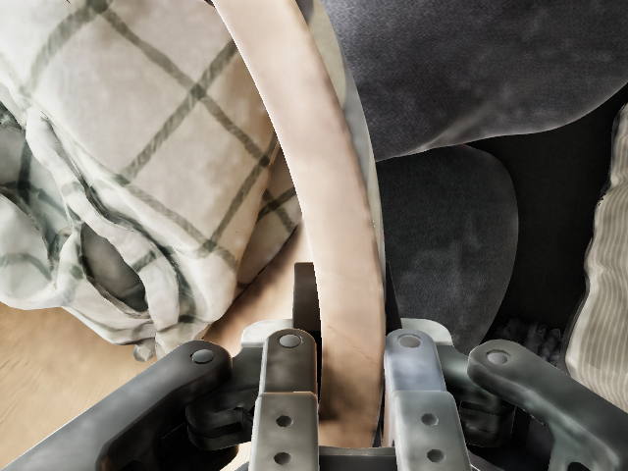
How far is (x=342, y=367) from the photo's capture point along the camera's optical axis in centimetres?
15.2

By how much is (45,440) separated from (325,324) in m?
0.060

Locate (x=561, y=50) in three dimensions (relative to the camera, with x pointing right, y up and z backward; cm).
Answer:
(15.3, 11.4, -42.1)

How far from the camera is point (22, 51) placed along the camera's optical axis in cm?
20.8

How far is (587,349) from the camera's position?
0.625 metres

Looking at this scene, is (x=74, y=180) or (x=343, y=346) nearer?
(x=343, y=346)

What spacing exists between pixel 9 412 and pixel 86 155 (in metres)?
0.152

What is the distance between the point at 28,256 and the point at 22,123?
0.052m

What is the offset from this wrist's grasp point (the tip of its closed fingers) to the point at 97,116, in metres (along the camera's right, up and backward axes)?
(-0.076, 0.053, -0.016)

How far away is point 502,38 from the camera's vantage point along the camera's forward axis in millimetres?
386

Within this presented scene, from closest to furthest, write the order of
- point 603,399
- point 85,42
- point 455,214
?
1. point 603,399
2. point 85,42
3. point 455,214

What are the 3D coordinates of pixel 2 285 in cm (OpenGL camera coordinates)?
(-11.9, -1.9, -26.1)

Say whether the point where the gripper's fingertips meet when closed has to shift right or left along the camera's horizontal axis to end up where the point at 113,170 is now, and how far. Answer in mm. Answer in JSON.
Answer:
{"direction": "left", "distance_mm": 74}

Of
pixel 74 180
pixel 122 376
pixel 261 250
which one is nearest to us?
pixel 74 180

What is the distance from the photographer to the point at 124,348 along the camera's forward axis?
1.068ft

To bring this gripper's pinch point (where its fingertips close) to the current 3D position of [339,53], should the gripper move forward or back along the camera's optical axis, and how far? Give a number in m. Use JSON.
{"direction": "back", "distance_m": 0.044}

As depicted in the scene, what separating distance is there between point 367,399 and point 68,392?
0.208 m

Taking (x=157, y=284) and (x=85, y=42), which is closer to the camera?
(x=85, y=42)

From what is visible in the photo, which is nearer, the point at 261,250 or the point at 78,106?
the point at 78,106

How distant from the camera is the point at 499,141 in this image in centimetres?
71.4

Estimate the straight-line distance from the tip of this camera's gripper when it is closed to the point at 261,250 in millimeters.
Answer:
95

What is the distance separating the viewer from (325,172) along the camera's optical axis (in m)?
0.132

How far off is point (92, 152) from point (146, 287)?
70mm

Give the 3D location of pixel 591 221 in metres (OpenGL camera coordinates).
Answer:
(0.291, 0.015, -0.714)

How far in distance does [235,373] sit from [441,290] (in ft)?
1.649

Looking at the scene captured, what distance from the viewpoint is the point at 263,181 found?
25.5 cm

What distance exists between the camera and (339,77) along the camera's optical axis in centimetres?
13.8
